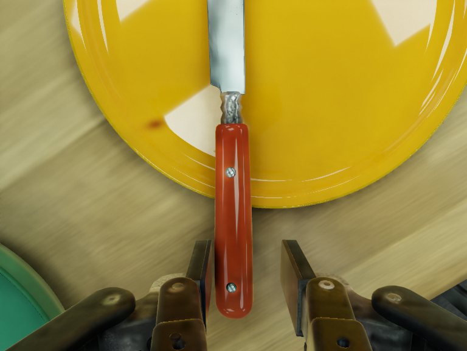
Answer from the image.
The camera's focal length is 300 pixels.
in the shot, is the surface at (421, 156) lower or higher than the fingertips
Higher.
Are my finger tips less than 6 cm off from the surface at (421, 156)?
Nope.
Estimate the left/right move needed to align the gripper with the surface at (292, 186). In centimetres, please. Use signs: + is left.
-2.2
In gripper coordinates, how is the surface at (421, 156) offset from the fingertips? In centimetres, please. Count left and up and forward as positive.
[-8.8, 4.6, 1.8]
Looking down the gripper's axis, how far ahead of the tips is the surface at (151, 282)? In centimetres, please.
1.3
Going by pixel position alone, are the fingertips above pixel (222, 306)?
Yep.
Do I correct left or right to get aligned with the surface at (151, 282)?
left
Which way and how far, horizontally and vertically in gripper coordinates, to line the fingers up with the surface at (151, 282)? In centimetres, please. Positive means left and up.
[4.9, -2.0]
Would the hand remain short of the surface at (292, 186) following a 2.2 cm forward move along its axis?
Nope.
